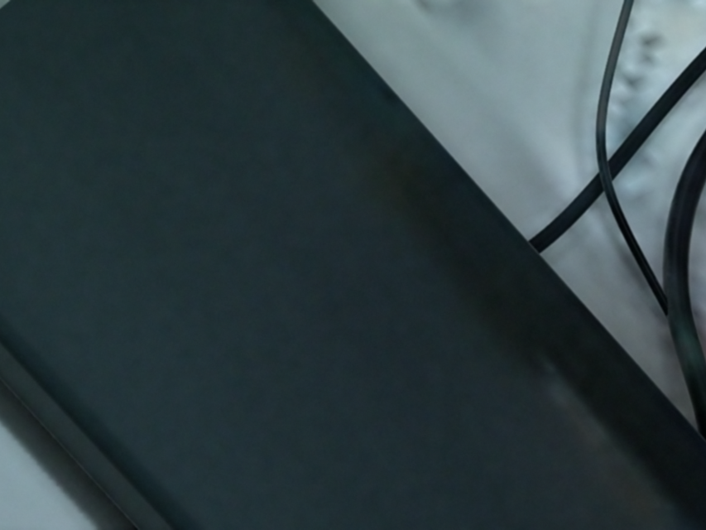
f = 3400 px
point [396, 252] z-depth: 63.1 cm.
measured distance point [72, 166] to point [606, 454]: 12.1 cm.
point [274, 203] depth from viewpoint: 64.0 cm.
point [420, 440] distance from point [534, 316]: 3.4 cm.
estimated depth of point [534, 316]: 62.0 cm.
